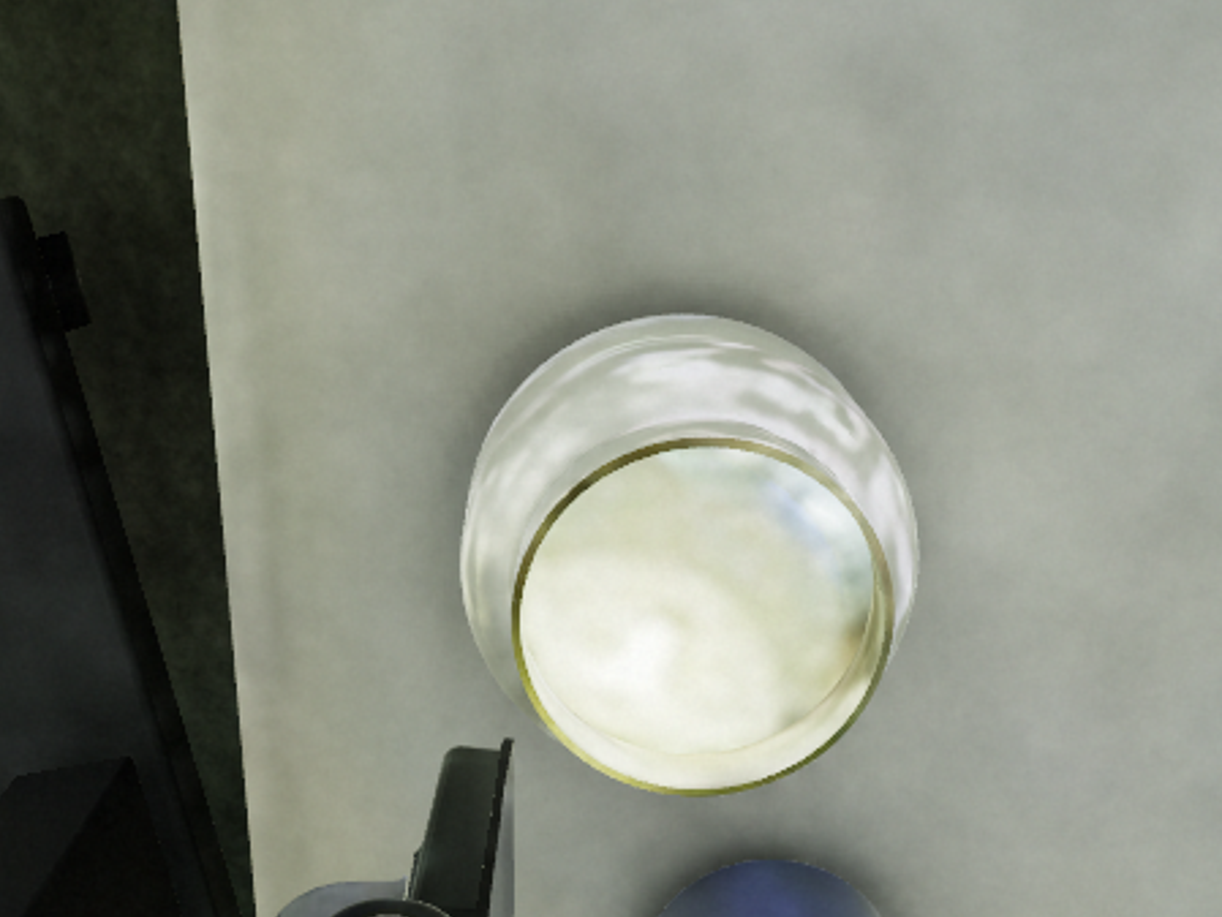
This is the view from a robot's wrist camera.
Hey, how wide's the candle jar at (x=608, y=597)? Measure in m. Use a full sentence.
Width-wise, the candle jar at (x=608, y=597) comes in at 0.077 meters.

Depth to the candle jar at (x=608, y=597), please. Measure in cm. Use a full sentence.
The candle jar at (x=608, y=597) appears at a camera distance of 23.6 centimeters.

